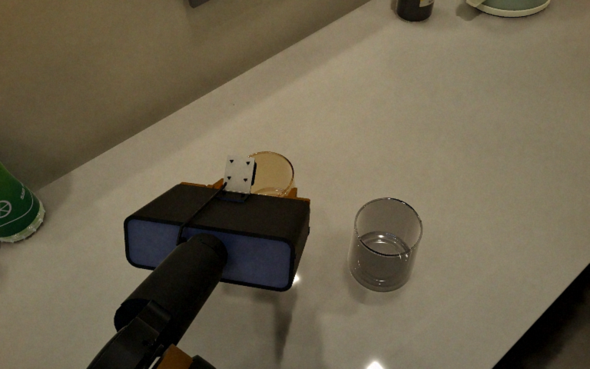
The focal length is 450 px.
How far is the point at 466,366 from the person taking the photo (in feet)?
1.530

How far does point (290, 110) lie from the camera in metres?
0.696

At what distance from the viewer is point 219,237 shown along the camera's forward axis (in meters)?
0.355

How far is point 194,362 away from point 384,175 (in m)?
0.427

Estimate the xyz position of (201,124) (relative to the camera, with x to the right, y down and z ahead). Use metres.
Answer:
(-0.143, -0.091, 0.689)

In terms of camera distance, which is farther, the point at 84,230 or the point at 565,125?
the point at 565,125

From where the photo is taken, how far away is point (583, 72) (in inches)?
27.81

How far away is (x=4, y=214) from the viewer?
54.3 centimetres

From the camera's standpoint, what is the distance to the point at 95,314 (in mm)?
522

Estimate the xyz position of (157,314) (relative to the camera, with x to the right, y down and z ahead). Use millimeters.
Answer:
(-80, 76, 261)

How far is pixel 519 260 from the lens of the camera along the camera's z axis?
531 mm

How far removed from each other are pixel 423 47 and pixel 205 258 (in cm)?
59.9

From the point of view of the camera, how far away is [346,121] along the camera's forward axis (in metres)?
0.675

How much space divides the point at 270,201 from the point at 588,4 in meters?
0.753

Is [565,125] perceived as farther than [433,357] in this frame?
Yes

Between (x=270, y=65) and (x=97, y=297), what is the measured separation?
0.448 metres

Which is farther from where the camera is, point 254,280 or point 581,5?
point 581,5
